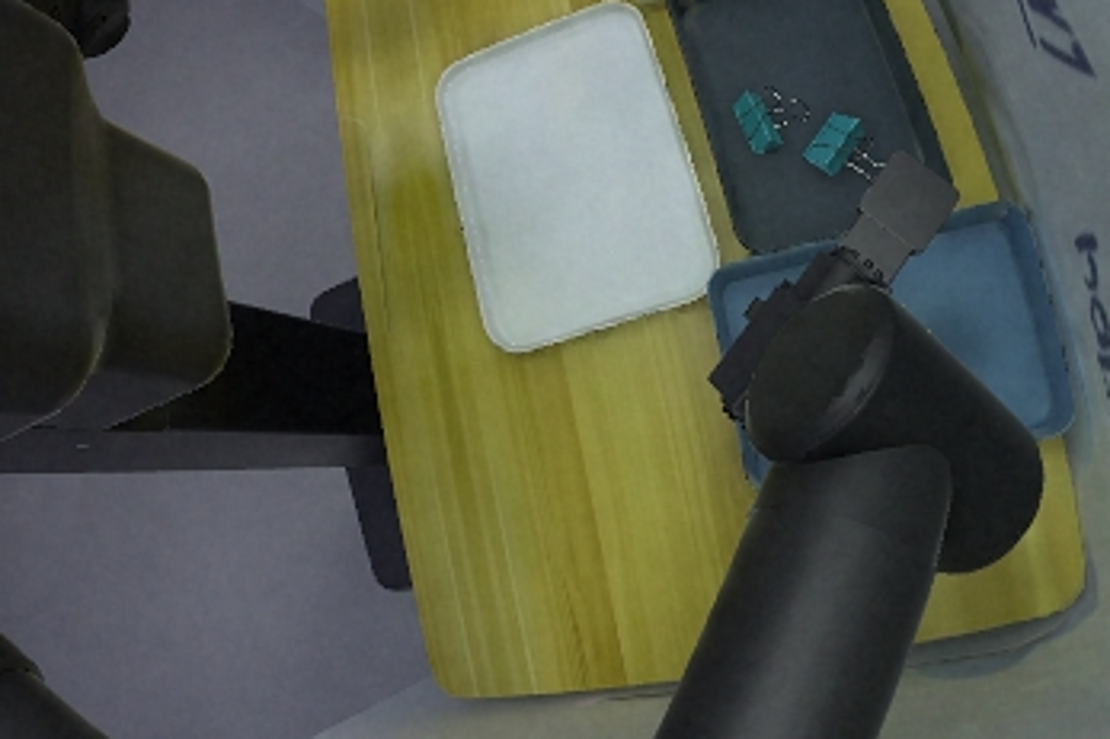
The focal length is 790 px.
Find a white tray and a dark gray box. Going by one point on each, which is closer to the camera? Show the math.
White tray: at (586, 238), depth ~ 69.7 cm
Dark gray box: at (817, 33), depth ~ 63.3 cm
Compare the depths: 63.3 < 69.7
Answer: dark gray box
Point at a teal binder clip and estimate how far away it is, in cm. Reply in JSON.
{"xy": [826, 158], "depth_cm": 60.6}
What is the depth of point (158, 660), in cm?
182.3
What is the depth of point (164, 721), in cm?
181.1
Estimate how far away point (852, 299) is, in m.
0.275
